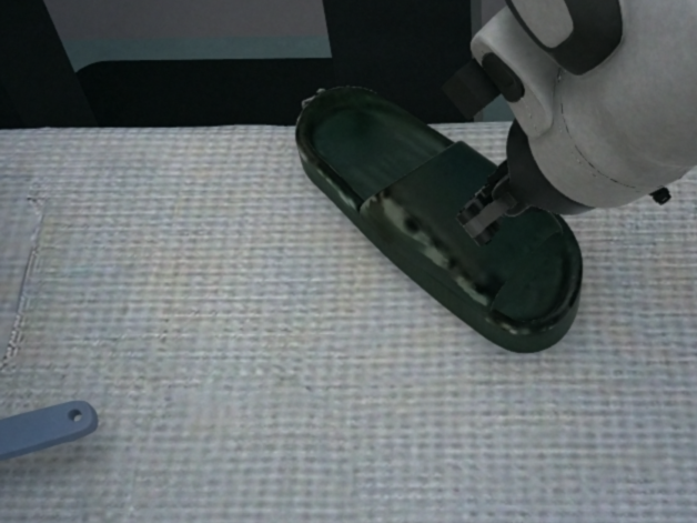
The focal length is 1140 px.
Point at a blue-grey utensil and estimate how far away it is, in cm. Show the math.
Location: (21, 434)
Edge pixels: (41, 408), (51, 446)
Apparent span = sqrt((51 - 41)^2 + (446 - 408)^2) = 39 px
Real span: about 2.8 cm
Depth = focal length * real span / apparent span = 1140 * 2.8 / 39 = 81.8 cm
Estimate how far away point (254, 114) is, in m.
1.745
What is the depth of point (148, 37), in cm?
208.2
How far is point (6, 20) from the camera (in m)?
1.211
